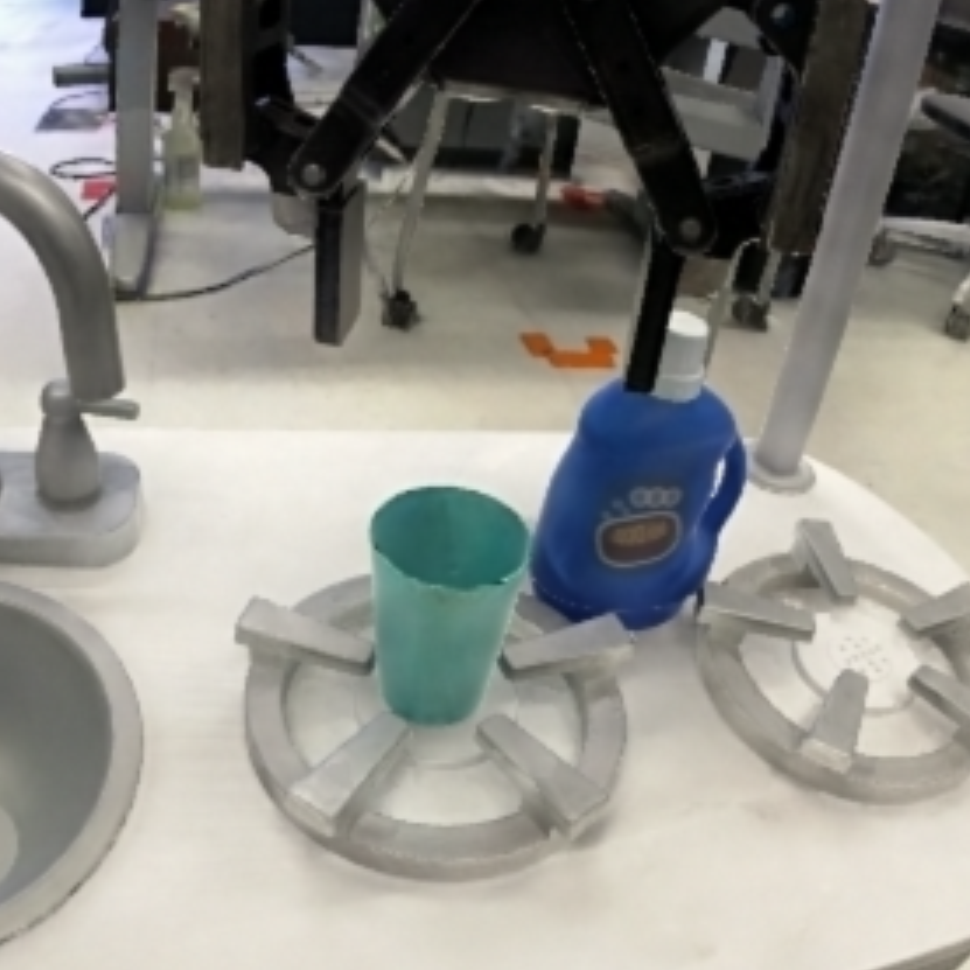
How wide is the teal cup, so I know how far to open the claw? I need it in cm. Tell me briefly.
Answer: About 4.1 centimetres.
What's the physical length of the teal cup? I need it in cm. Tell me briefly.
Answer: Looks like 7.7 centimetres.
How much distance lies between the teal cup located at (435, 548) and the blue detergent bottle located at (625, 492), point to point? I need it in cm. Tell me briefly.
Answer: Looks like 6.9 centimetres.
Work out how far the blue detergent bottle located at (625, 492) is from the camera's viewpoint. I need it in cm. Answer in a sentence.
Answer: It's roughly 33.3 centimetres from the lens.
